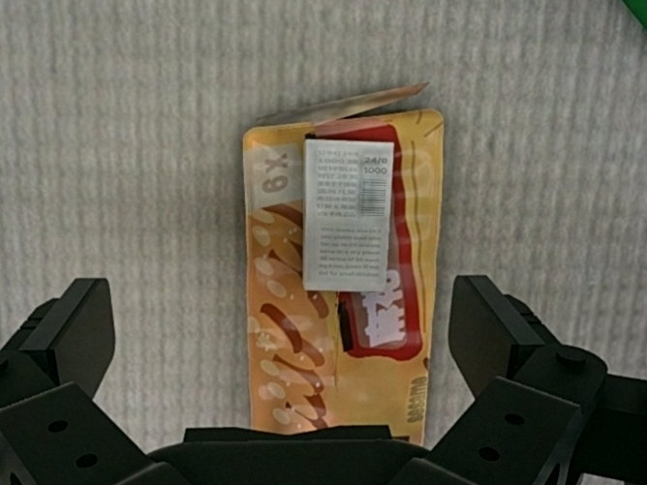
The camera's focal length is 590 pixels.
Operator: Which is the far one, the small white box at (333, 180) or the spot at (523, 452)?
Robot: The small white box at (333, 180), it's more distant.
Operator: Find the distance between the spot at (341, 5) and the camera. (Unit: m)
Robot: Somewhere near 0.231 meters.
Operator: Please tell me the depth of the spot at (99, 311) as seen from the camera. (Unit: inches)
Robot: Maybe 5.3 inches.
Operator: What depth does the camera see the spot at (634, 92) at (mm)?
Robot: It's roughly 248 millimeters from the lens.
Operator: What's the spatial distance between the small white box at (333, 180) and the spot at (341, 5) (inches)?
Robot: My estimate is 2.9 inches.
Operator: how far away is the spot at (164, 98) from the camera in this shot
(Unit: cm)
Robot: 23.1 centimeters or so.
